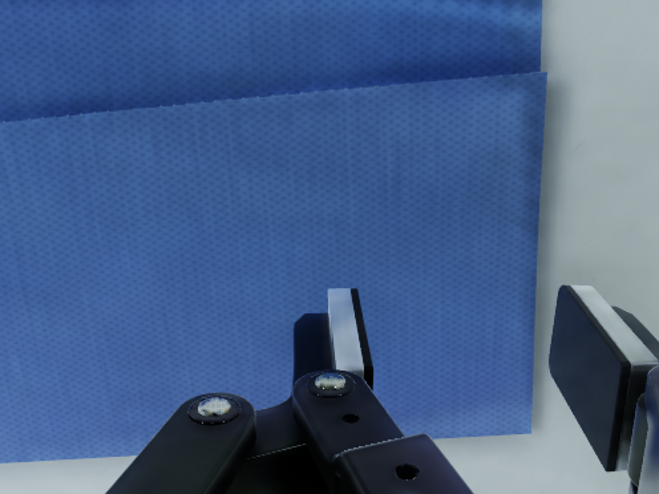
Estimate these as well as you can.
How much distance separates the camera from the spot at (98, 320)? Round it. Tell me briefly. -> The camera sees the spot at (98, 320) at a depth of 9 inches.
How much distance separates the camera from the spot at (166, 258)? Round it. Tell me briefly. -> The camera sees the spot at (166, 258) at a depth of 8 inches.
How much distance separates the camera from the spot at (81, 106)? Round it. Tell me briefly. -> The camera sees the spot at (81, 106) at a depth of 8 inches.
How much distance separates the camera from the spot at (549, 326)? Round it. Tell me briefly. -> The camera sees the spot at (549, 326) at a depth of 9 inches.
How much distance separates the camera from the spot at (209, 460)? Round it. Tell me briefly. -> The camera sees the spot at (209, 460) at a depth of 4 inches.
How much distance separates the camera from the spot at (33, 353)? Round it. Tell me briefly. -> The camera sees the spot at (33, 353) at a depth of 9 inches.
